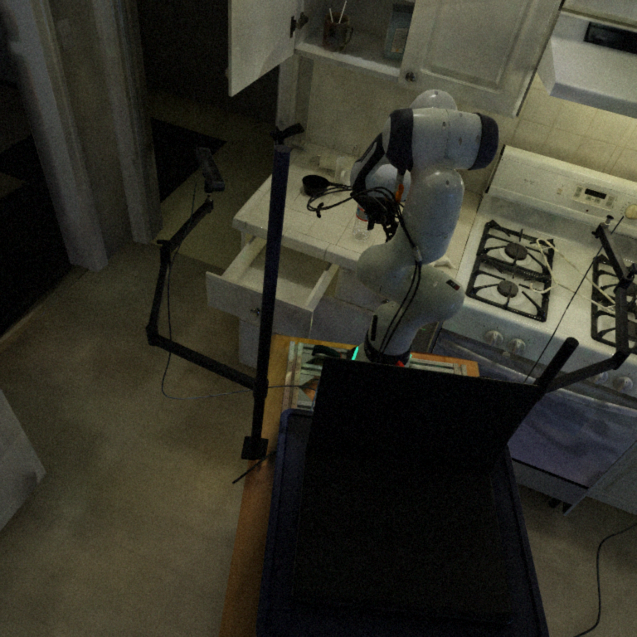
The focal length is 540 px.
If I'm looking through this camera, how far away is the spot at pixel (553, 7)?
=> ~1.41 meters.
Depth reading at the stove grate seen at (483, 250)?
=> ~1.90 meters.
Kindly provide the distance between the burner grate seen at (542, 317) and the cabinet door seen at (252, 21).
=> ~1.21 meters.
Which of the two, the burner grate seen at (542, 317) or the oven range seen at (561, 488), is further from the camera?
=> The oven range.
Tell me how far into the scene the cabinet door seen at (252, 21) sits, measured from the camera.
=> ~1.46 meters.
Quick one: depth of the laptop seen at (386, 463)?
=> ~1.08 meters.
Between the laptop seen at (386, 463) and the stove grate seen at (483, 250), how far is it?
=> ~1.07 meters.
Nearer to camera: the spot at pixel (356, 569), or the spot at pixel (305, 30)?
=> The spot at pixel (356, 569).
